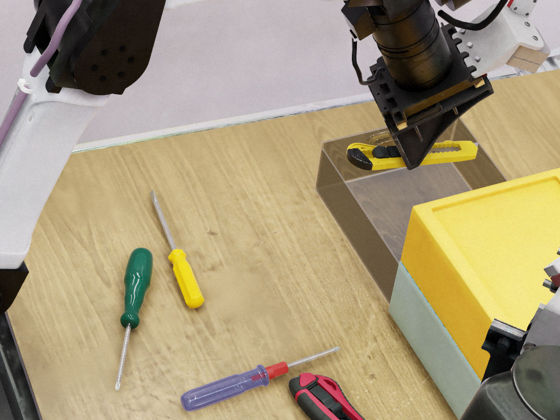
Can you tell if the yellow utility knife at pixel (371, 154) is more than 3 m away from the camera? No.
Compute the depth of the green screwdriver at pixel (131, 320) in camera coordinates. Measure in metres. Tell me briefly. Close to 1.52 m.
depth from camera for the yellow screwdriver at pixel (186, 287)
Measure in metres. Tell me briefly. Its depth is about 1.55 m.
